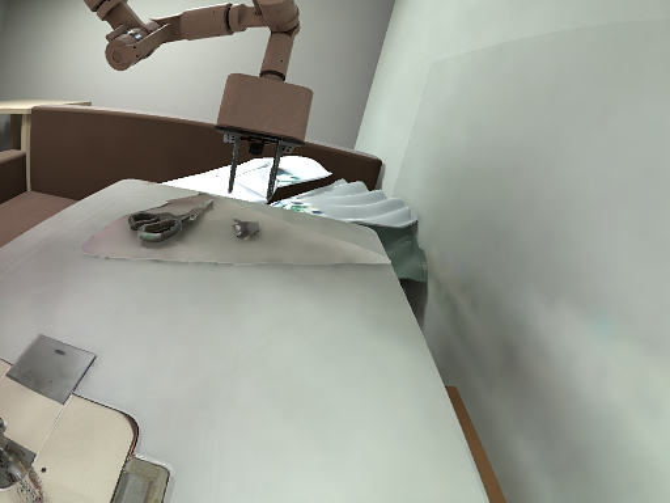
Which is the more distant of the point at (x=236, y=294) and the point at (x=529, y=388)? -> The point at (x=529, y=388).
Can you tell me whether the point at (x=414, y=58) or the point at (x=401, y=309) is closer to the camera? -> The point at (x=401, y=309).
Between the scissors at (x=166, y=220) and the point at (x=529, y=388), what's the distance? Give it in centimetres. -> About 58.1 cm.
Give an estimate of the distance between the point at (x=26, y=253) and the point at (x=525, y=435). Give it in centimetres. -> About 71.2 cm.
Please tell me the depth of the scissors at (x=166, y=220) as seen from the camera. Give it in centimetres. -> About 42.6 cm.
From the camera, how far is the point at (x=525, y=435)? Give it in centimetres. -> About 37.5 cm.
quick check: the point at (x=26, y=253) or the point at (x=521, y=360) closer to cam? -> The point at (x=26, y=253).
